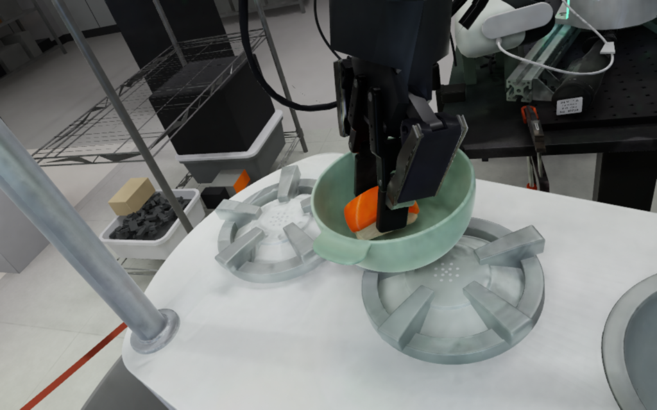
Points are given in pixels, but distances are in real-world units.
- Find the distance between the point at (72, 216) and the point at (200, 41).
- 187.5 centimeters.
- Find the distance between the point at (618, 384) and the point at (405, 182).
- 16.9 centimeters.
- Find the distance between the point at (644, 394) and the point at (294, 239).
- 26.8 centimeters.
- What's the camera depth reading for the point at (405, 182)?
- 27.1 centimeters.
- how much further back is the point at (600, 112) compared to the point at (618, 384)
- 42.0 centimeters.
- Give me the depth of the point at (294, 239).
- 39.7 centimeters.
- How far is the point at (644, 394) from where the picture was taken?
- 29.6 centimeters.
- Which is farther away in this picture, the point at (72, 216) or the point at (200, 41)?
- The point at (200, 41).
